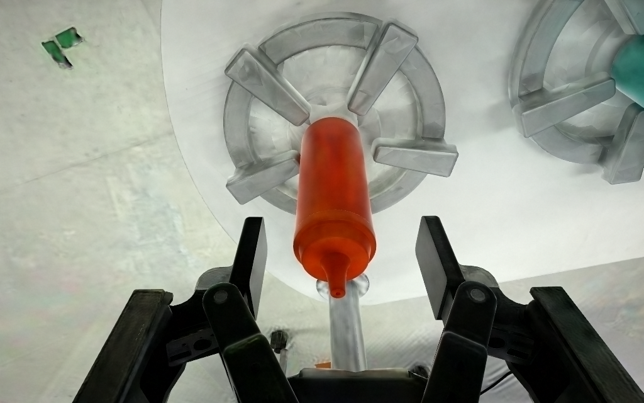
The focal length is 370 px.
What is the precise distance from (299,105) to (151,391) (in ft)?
0.465

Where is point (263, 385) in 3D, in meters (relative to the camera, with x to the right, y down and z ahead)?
(-0.014, 0.045, 0.090)

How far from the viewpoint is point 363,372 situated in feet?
0.330

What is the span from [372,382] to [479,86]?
0.595 ft

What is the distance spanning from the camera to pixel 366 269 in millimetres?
307

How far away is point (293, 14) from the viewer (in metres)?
0.192

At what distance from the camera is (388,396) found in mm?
94

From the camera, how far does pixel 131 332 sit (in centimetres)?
10.2

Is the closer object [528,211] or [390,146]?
[390,146]

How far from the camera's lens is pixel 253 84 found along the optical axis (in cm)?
18.8

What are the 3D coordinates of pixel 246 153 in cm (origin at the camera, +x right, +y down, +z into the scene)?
(-4.6, -2.9, 22.9)

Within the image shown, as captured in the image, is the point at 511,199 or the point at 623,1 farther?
the point at 511,199

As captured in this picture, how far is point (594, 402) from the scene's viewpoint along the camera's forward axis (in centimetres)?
9.1

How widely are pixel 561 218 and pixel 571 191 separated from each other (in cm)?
2.5

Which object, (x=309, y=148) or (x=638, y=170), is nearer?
(x=309, y=148)

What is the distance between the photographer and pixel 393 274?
311 mm

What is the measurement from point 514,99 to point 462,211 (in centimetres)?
8.8

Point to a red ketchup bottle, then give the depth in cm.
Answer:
[339, 164], 17.4 cm
